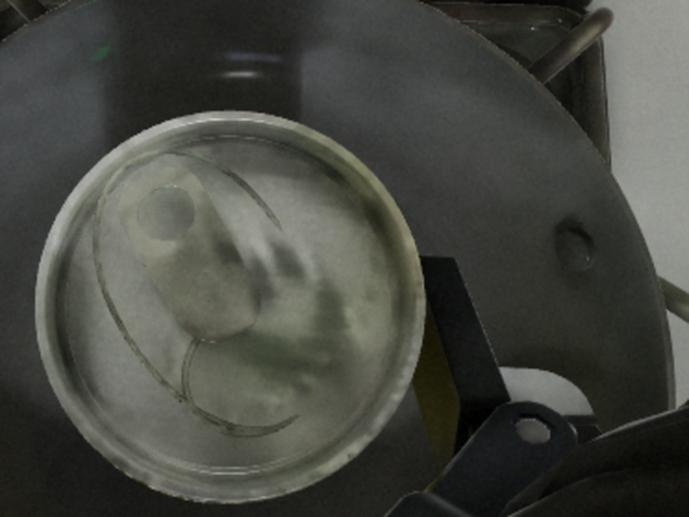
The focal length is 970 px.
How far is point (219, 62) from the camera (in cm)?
28.6
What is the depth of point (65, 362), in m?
0.137
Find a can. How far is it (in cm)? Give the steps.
Pixel: (236, 360)
Edges: (230, 111), (230, 504)
Apparent span = 504 - 111 = 393 px
Real span ≈ 5.4 cm
Distance = focal length × real span / apparent span = 970 × 5.4 / 393 = 13.3 cm
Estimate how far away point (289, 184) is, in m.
0.141
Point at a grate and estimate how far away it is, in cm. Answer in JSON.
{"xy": [593, 23], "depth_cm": 30.6}
